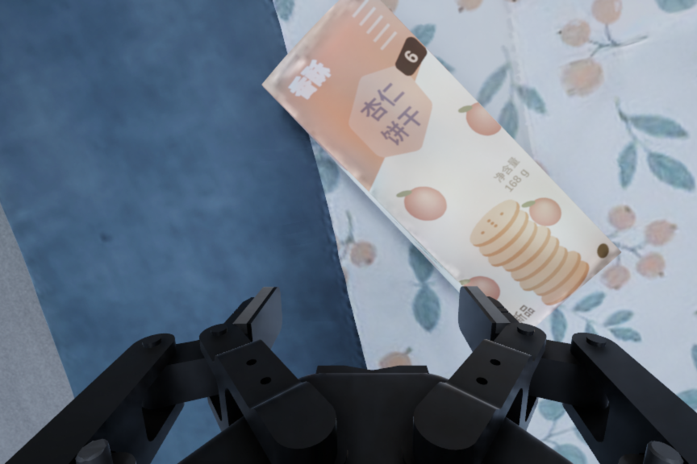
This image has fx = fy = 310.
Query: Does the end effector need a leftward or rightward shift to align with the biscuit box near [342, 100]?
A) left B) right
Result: A
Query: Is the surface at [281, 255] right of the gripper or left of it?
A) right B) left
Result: B
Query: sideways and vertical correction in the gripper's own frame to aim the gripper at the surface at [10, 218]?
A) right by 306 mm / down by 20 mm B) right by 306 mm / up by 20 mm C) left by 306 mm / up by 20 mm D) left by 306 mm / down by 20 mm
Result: C
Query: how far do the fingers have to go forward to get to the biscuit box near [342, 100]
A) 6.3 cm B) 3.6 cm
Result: A
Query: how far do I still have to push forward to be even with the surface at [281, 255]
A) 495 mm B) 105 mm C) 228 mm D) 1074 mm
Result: B
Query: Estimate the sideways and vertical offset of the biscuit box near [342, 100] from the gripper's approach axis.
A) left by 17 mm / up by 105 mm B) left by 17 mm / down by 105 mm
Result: A
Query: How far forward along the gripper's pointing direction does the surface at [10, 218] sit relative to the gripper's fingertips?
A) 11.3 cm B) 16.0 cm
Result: A
